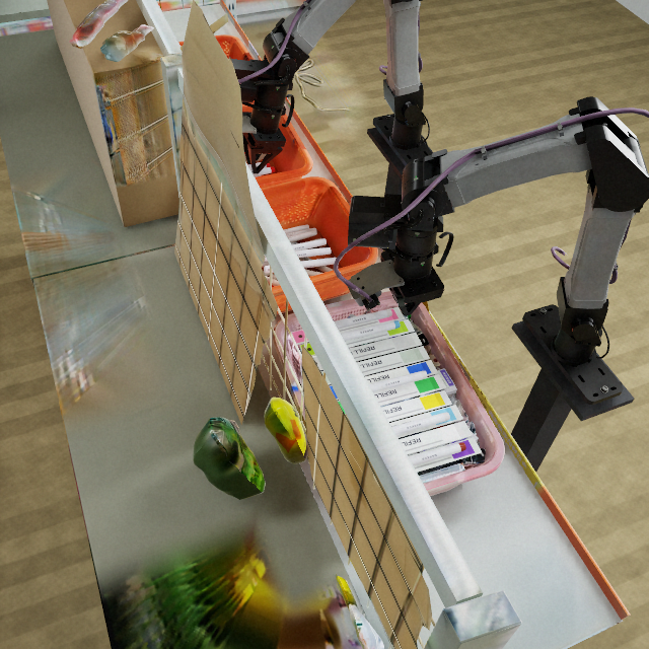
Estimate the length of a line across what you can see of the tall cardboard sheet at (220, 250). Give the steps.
Real size ≈ 52.1 cm
Endpoints: (184, 35), (247, 405)
Size in the image = √((247 − 184)² + (405 − 35)²) = 375 px
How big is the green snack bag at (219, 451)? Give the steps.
Real size ≈ 11.9 cm
Endpoints: (204, 424), (246, 498)
Size in the image = √((246 − 204)² + (498 − 424)²) = 85 px
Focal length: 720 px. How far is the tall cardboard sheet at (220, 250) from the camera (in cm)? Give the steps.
Depth = focal length × real size / size in the image = 720 × 52.1 / 375 = 100.0 cm
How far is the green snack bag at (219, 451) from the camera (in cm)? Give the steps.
Depth = focal length × real size / size in the image = 720 × 11.9 / 85 = 100.8 cm
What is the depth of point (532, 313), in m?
1.259
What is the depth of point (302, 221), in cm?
141.5
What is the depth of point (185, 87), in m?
1.040
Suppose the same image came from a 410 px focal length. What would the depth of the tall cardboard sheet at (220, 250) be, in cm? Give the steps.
Depth = focal length × real size / size in the image = 410 × 52.1 / 375 = 57.0 cm
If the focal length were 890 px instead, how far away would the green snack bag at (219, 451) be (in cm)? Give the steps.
Depth = focal length × real size / size in the image = 890 × 11.9 / 85 = 124.6 cm
